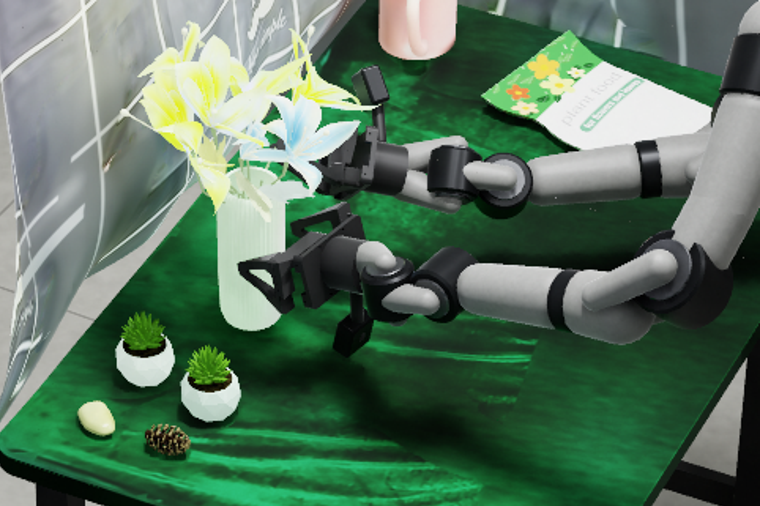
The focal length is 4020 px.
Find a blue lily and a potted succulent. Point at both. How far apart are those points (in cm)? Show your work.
Blue lily: at (308, 147), depth ≈ 428.1 cm
Potted succulent: at (208, 379), depth ≈ 428.4 cm
Gap in the image plane ≈ 26.8 cm
Depth gap = 428.4 - 428.1 = 0.3 cm
Distance = √(gap in the image plane² + depth gap²) = √(26.8² + 0.3²) = 26.8 cm
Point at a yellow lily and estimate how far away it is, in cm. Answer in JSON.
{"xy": [240, 106], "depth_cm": 427.8}
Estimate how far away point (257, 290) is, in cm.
439.2
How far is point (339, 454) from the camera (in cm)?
426.7
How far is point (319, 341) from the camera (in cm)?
442.0
